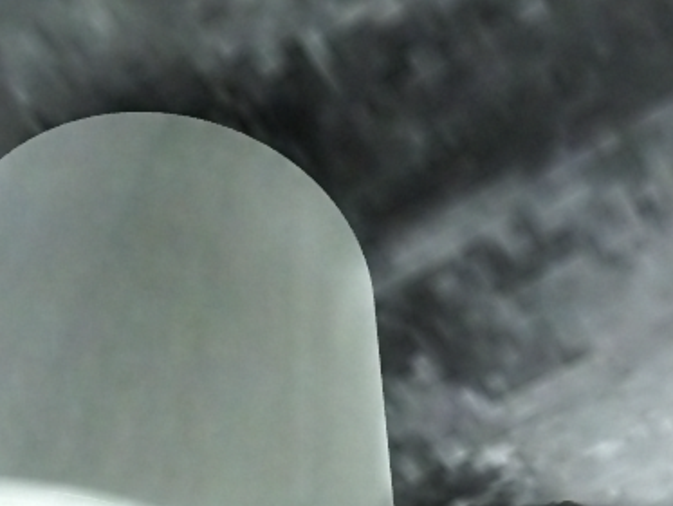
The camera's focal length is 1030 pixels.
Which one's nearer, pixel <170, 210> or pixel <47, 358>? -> pixel <47, 358>
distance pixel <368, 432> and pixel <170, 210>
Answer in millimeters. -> 40 millimetres
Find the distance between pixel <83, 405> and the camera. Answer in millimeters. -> 99 millimetres
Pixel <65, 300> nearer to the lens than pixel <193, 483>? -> no
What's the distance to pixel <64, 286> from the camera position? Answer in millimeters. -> 118 millimetres
